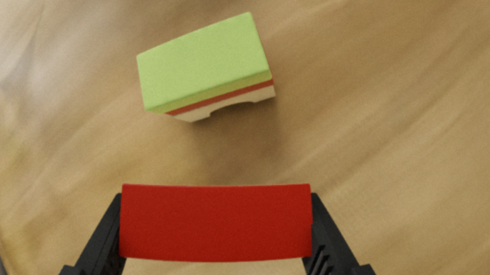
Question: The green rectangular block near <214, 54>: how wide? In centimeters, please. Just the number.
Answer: 3

